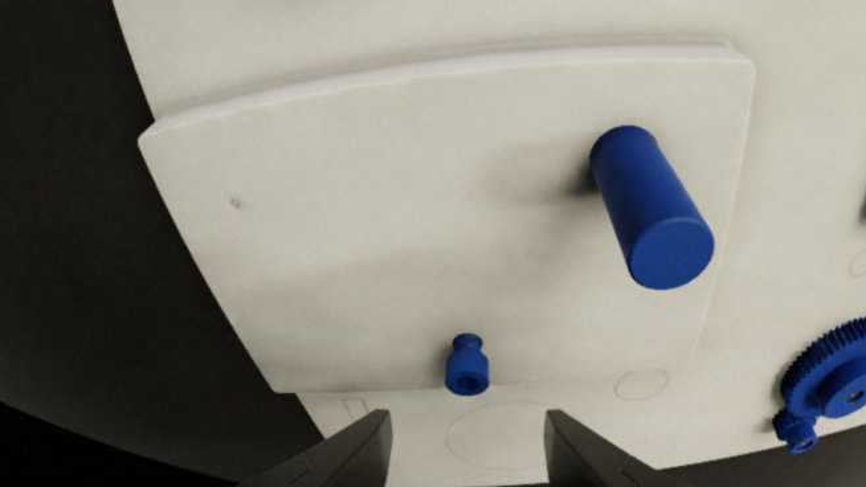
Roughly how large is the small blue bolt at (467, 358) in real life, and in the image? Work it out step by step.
Real size ≈ 1.9 cm
Edges: (467, 333), (467, 395)
Apparent size = 395 - 333 = 62 px
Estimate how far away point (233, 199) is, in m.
0.12
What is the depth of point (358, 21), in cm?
10.1
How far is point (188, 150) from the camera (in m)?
0.11
